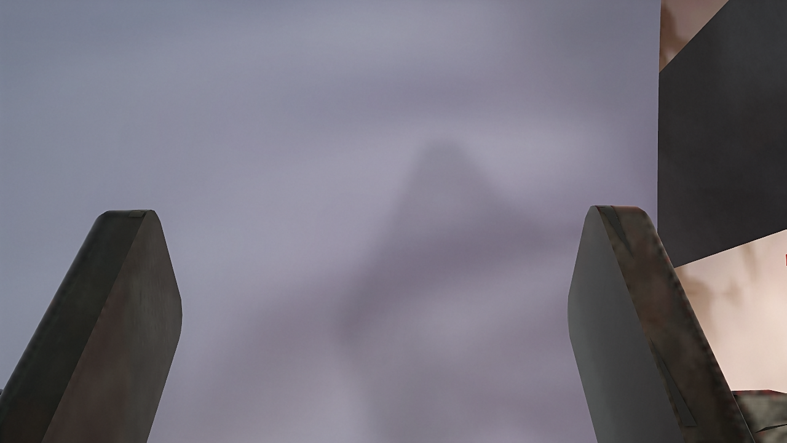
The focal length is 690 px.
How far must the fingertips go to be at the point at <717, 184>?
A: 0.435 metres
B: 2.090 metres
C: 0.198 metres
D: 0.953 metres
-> A
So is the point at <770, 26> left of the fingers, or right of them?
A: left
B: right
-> B
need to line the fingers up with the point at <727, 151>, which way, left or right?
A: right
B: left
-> A
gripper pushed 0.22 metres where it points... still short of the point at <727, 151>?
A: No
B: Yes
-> B
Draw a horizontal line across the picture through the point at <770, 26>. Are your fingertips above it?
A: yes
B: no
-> B
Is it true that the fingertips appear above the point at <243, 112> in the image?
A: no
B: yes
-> A
